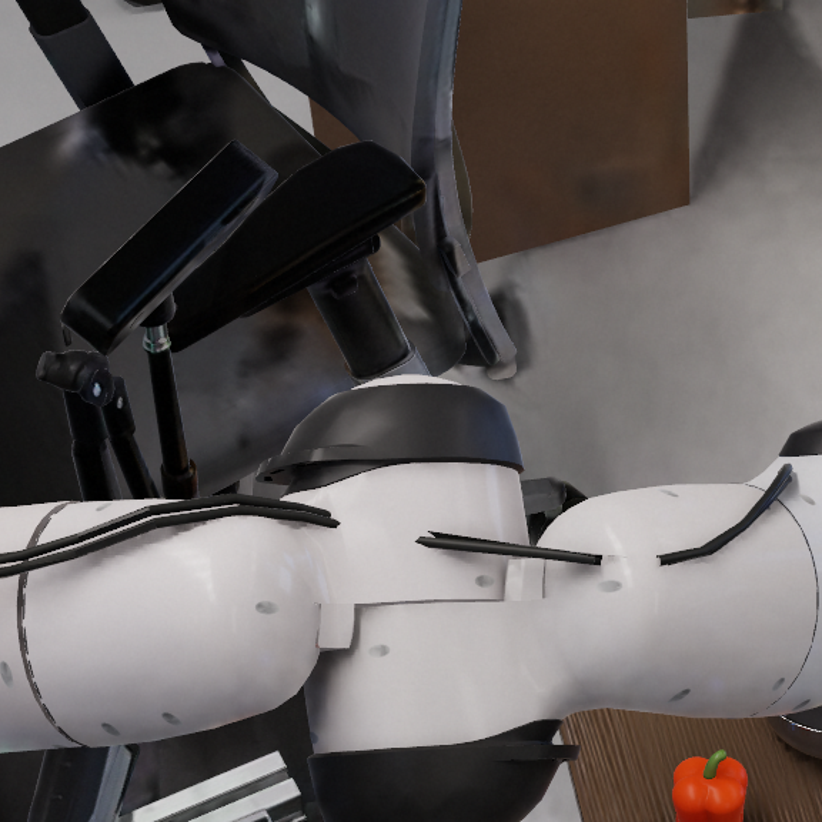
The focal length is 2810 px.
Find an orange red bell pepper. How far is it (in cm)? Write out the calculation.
Location: (724, 784)
Edges: (673, 785), (747, 785)
Size in pixels = 747 - 673 = 74 px
Actual size: about 4.6 cm
Depth = focal length * actual size / size in pixels = 2810 * 4.6 / 74 = 174.7 cm
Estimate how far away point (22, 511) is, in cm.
125.1
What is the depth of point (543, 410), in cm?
301.2
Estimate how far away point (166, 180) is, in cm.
250.3
